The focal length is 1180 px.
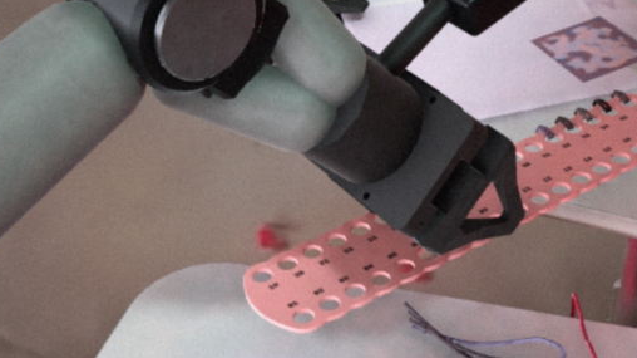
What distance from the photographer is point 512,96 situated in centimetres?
82.7

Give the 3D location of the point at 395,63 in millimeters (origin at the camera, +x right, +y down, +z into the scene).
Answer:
(37, -56, 569)

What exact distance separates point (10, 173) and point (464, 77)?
18.33 inches

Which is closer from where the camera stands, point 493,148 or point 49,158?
point 49,158

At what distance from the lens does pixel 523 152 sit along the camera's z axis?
2.292ft

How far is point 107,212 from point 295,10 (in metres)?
1.816

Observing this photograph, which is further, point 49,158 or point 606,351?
point 606,351

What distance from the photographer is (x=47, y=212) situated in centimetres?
230.8

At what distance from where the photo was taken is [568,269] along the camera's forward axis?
6.852 ft

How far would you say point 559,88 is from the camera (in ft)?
2.732

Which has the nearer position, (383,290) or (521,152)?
(383,290)

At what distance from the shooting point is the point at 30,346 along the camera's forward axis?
2.004m

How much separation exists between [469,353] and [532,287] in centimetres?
145.6

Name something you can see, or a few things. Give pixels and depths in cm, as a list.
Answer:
- red thread (572, 314): 67.9 cm
- pink thread organizer (345, 269): 62.3 cm

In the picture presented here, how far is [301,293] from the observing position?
24.01 inches

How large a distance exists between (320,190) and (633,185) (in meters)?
1.590

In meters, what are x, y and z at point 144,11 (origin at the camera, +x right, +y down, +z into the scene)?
(-0.065, -0.063, 0.446)

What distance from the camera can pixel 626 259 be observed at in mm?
1119
